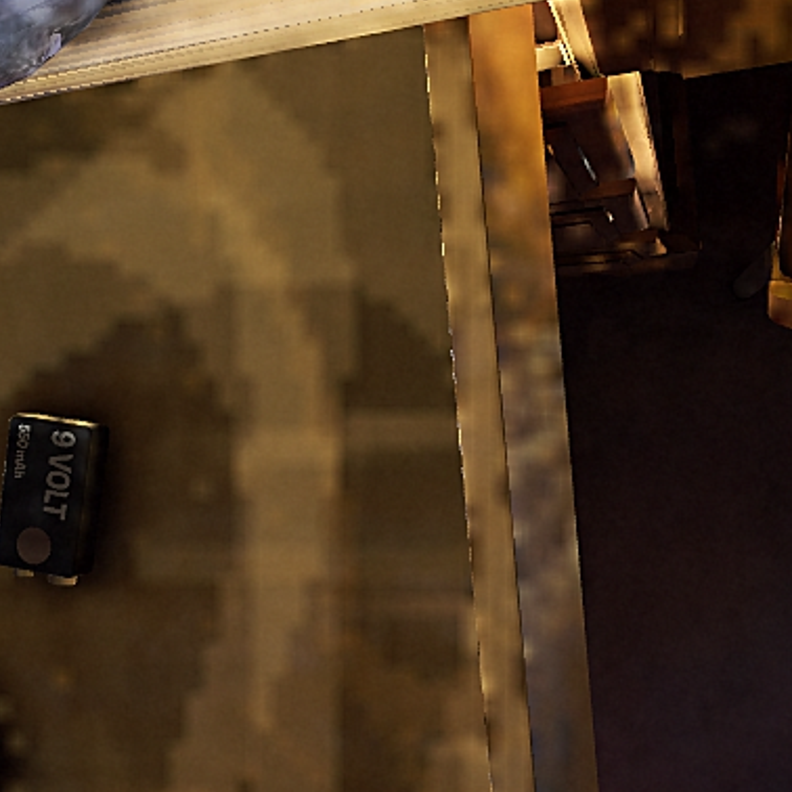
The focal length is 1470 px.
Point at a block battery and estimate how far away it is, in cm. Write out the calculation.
Location: (45, 520)
Endpoints: (41, 573), (61, 419)
Span in pixels = sqrt((61 - 41)**2 + (573 - 419)**2) = 155 px
Physical span ~ 4.5 cm
Distance = focal length * physical span / span in pixels = 1470 * 4.5 / 155 = 42.7 cm
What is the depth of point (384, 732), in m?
0.418
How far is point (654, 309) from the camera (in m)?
0.959
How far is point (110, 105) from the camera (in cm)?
42.8
